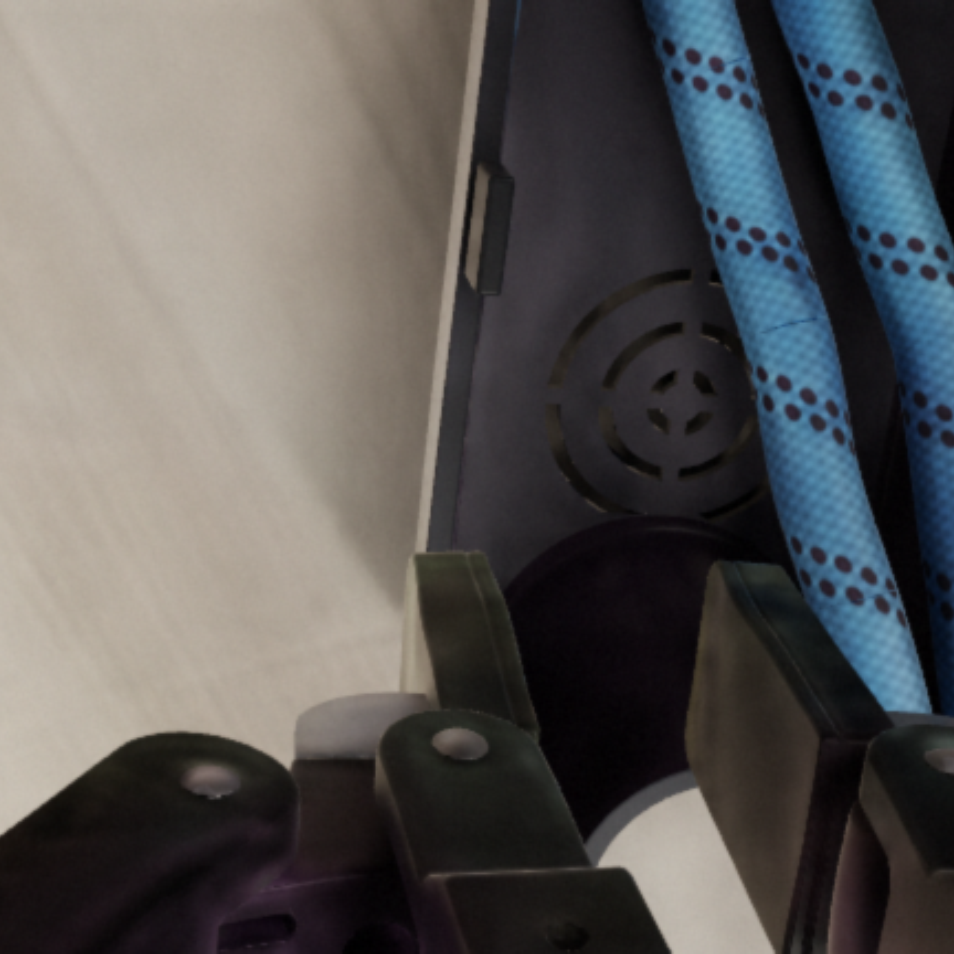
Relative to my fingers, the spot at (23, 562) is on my left.
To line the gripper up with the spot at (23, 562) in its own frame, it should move 7.4cm left and 4.1cm down.
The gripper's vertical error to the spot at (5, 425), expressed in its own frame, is 1.6cm down.
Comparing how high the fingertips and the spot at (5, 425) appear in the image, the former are lower.
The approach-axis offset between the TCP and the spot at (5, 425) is 11.4cm.
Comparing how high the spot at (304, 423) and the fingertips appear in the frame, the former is higher.
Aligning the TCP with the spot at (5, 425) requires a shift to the left.
